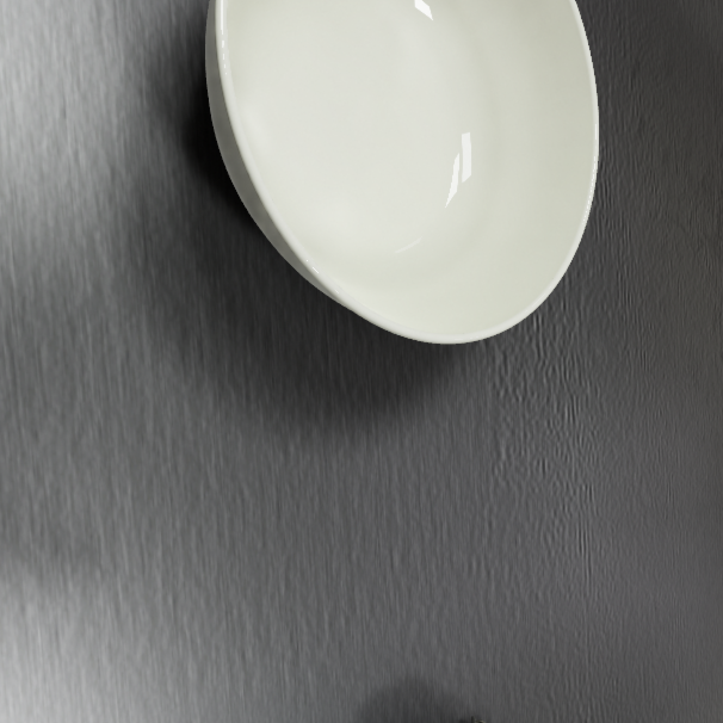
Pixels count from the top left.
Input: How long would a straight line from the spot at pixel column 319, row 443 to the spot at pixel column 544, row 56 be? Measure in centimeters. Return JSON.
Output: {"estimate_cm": 14.4}
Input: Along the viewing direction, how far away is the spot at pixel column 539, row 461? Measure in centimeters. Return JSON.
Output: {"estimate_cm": 33.0}
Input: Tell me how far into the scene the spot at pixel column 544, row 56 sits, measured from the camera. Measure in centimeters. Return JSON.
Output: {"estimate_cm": 27.3}
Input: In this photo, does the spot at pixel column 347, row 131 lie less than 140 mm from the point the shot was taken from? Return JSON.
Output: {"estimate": false}
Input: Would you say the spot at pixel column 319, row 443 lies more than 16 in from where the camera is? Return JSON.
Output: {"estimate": false}
